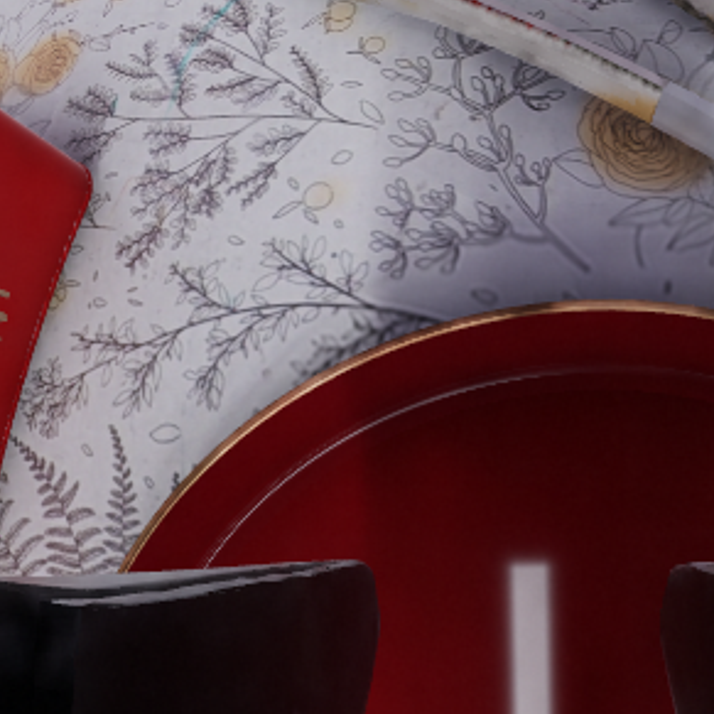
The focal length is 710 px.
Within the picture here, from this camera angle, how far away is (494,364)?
178mm

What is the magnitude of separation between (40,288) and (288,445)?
106 mm

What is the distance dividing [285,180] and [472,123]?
57mm

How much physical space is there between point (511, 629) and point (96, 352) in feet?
0.494

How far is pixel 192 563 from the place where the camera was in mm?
191

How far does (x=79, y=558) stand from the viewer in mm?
208

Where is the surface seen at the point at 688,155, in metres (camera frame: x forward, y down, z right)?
(0.184, -0.061, 0.091)

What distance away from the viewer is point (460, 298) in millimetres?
192

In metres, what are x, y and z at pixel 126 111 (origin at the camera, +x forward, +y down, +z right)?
(0.236, -0.087, -0.084)

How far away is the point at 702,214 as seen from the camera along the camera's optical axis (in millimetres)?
179

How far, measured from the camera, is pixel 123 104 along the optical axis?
238mm

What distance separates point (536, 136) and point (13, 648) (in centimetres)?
19.5

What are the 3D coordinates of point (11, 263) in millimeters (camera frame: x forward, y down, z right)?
(205, -31, -108)

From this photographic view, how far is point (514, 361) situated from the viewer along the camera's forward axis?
17.7 centimetres

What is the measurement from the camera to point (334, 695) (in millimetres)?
73

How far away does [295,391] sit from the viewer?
0.168 meters

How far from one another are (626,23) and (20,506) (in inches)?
9.68
